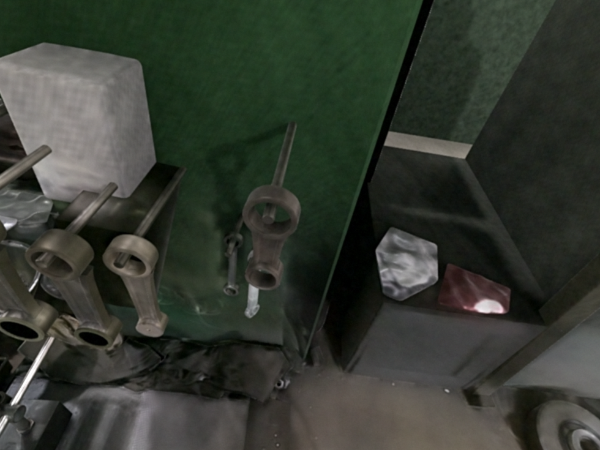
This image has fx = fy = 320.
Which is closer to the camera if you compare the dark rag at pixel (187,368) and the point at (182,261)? the point at (182,261)
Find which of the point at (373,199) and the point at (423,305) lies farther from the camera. the point at (373,199)
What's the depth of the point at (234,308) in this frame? 54.0cm
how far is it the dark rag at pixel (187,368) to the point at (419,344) 38.7cm
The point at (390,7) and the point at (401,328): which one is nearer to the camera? the point at (390,7)
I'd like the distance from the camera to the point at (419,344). 52.5cm
